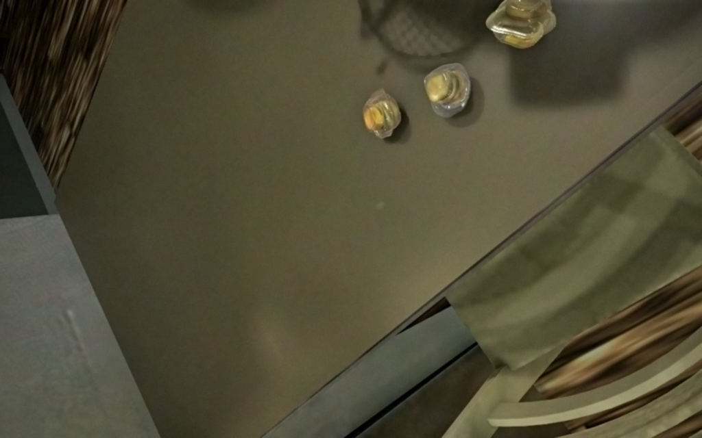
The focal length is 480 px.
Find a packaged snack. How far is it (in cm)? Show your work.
Position in the image: (448, 88)
Endpoints: (442, 65), (455, 114)
Span in pixels = √((455 − 442)² + (114 − 65)²) = 51 px
Real span ≈ 4.4 cm
Depth = focal length × real span / span in pixels = 480 × 4.4 / 51 = 41.4 cm
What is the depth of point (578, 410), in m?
0.570
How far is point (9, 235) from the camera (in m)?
1.494
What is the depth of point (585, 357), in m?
1.257
